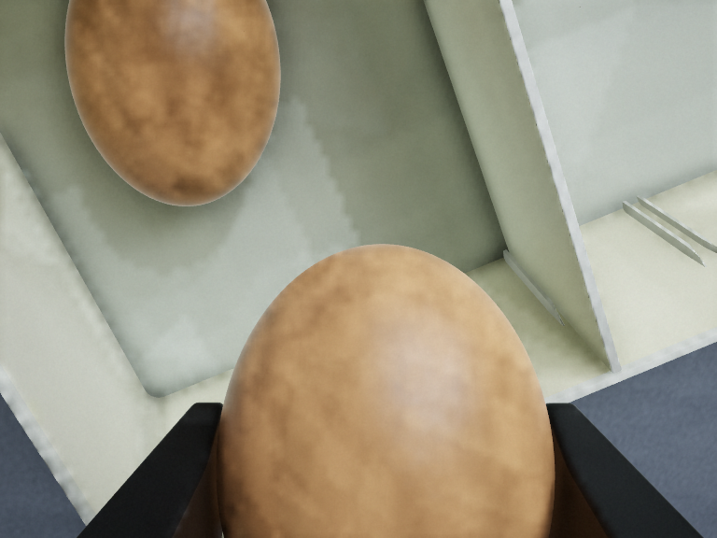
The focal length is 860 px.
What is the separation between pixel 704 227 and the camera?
21.1 cm

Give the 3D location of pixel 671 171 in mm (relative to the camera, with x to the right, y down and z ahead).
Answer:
(85, -26, 233)

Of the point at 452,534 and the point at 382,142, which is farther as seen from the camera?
the point at 382,142

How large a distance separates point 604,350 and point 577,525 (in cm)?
7.5

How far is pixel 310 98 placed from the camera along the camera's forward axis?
0.691 ft

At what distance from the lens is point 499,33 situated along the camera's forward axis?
151 mm

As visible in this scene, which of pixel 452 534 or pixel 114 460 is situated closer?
pixel 452 534

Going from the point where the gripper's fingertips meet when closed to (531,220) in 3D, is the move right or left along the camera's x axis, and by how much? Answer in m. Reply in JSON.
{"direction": "right", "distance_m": 0.036}

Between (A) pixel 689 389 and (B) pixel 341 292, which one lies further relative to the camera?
(A) pixel 689 389

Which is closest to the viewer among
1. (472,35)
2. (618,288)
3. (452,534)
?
(452,534)

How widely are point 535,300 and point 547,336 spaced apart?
0.017m

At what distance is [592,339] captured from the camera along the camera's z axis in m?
0.179

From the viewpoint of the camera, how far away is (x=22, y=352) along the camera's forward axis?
16.6cm

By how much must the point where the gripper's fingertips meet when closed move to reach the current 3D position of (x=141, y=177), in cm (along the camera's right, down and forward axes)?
(-4.7, -4.1, 5.4)

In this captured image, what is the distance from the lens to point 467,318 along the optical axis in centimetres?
9.9

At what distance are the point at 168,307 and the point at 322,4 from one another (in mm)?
86

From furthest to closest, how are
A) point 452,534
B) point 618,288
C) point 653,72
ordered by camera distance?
1. point 653,72
2. point 618,288
3. point 452,534

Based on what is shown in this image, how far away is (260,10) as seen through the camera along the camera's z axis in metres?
0.172

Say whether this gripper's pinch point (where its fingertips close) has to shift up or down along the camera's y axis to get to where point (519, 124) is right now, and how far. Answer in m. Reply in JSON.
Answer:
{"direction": "up", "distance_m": 0.050}

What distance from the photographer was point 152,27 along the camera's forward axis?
15.9 cm

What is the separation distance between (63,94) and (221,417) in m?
0.123

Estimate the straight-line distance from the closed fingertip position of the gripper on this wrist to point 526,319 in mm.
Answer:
90

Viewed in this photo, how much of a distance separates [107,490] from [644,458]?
16.9cm

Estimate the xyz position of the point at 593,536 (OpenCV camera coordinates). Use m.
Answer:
(0.026, 0.030, 0.097)

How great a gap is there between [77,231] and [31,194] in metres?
0.014

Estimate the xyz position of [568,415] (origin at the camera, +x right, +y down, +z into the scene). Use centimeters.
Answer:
(2.8, 1.9, 11.4)

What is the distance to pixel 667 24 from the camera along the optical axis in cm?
21.8
